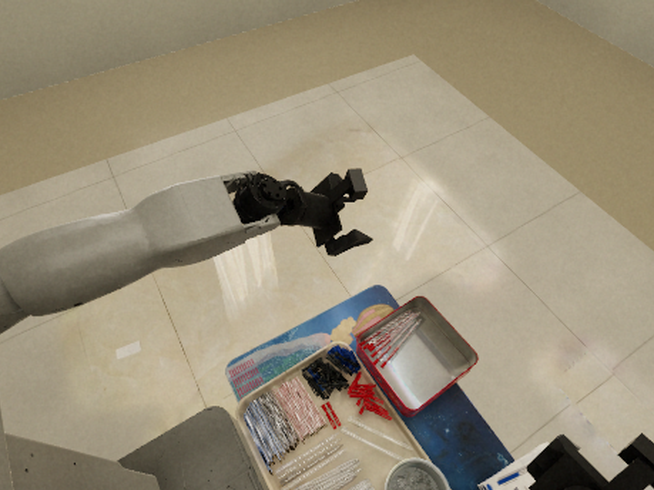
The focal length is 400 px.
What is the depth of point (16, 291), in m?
0.46
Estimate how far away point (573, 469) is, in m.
0.43
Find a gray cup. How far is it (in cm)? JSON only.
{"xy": [439, 479], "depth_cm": 70.8}
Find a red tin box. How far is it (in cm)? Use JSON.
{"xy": [431, 362], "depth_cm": 87.1}
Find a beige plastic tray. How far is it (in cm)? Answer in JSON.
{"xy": [378, 472], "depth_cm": 75.4}
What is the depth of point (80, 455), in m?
0.49
